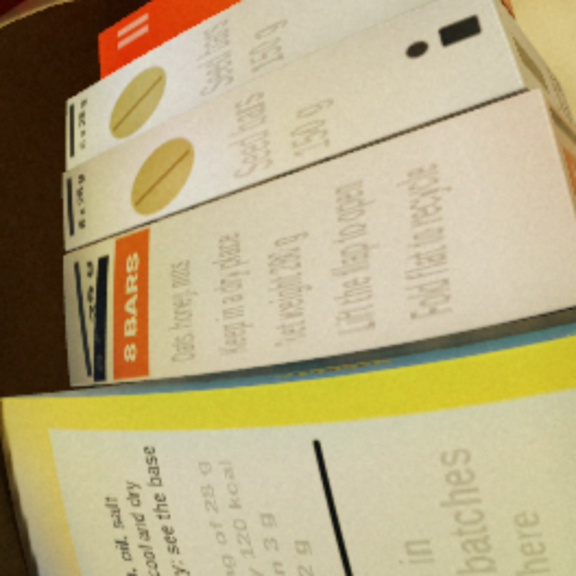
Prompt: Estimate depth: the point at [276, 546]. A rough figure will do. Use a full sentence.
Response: The point at [276, 546] appears at a camera distance of 5 inches.

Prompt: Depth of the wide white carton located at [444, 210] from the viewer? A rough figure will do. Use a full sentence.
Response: Along the camera's viewing axis, the wide white carton located at [444, 210] is 5 inches out.

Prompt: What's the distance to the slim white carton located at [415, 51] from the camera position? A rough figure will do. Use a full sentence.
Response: From the lens, the slim white carton located at [415, 51] is about 5 inches away.

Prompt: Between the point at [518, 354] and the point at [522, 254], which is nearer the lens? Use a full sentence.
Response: Between the point at [522, 254] and the point at [518, 354], the lens is nearest to the point at [518, 354].

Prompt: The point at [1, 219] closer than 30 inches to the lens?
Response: Yes.

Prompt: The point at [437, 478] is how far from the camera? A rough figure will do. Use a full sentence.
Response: The camera is separated from the point at [437, 478] by 4 inches.

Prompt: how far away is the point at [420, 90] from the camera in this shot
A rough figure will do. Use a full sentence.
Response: Seen from the camera, the point at [420, 90] lies at a depth of 5 inches.

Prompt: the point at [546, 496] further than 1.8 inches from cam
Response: Yes.

